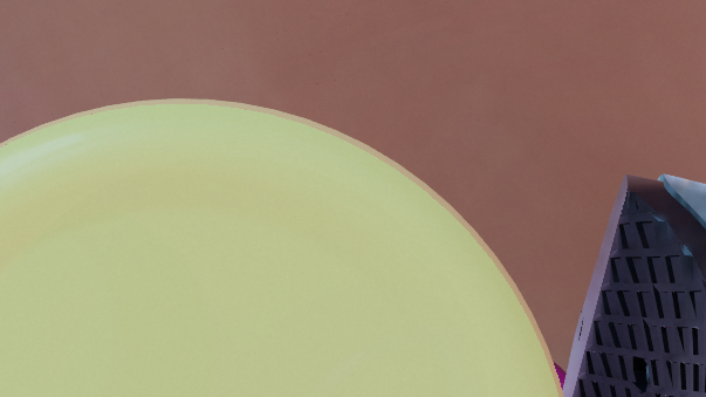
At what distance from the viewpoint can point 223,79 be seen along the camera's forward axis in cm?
26.3

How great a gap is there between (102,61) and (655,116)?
0.134m

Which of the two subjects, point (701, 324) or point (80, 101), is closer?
point (701, 324)

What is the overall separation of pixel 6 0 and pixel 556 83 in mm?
135

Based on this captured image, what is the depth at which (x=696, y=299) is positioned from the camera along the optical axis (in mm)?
68

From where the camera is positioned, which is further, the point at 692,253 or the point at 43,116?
the point at 43,116

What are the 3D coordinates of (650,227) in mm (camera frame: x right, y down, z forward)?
(19, 2, 73)

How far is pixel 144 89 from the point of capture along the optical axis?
26.1cm

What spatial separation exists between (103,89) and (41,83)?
0.049 feet

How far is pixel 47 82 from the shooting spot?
259 millimetres

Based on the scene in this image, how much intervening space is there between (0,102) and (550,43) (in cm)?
13.4

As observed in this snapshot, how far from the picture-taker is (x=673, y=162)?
270mm

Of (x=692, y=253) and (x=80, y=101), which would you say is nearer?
(x=692, y=253)

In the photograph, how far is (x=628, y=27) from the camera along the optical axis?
0.897ft

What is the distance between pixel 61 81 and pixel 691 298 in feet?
0.702

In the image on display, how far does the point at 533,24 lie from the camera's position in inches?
10.69

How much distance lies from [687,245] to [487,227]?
7.65 inches

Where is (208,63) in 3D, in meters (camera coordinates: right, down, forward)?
(-0.035, -0.033, 0.263)

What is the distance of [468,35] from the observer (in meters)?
0.270

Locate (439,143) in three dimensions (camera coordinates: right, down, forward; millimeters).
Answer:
(21, -13, 265)

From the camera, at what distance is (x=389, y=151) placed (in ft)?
0.865
